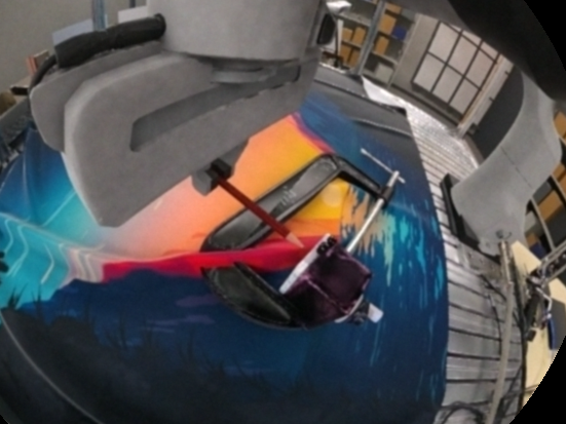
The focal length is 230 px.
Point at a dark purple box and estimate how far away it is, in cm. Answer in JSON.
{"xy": [326, 274], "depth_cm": 15.6}
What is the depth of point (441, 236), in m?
0.32
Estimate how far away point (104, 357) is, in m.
0.15
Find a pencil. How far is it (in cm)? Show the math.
Position in the image: (275, 223)
Opposite edges: (218, 179), (306, 250)
Apparent span = √((306 − 218)² + (250 − 179)²) = 113 px
Actual span ≈ 9.0 cm
Depth = focal length × actual span ÷ apparent span = 230 × 9.0 ÷ 113 = 18.3 cm
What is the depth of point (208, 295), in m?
0.21
